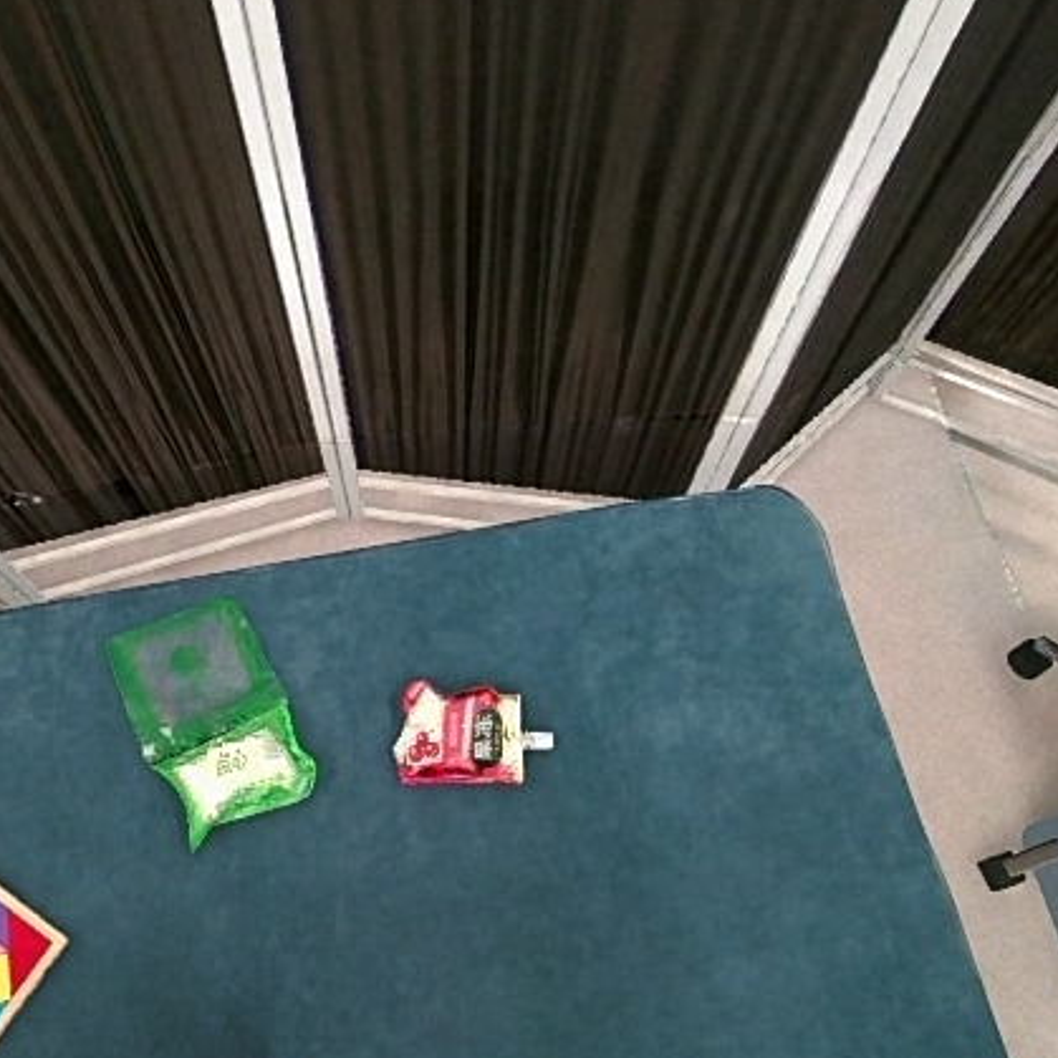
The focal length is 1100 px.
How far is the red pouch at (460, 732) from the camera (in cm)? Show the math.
Physical span ≈ 11.0 cm
Opposite edges: (401, 732), (527, 732)
Apparent span = 527 - 401 = 126 px
Distance = focal length · physical span / apparent span = 1100 · 11.0 / 126 = 96.0 cm
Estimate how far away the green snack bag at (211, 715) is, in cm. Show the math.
Physical span ≈ 13.5 cm
Opposite edges: (139, 749), (280, 683)
Apparent span = √((280 - 139)² + (749 - 683)²) = 156 px
Distance = focal length · physical span / apparent span = 1100 · 13.5 / 156 = 95.2 cm
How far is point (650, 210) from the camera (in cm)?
107.3
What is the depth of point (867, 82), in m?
0.898
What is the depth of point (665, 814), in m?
0.946
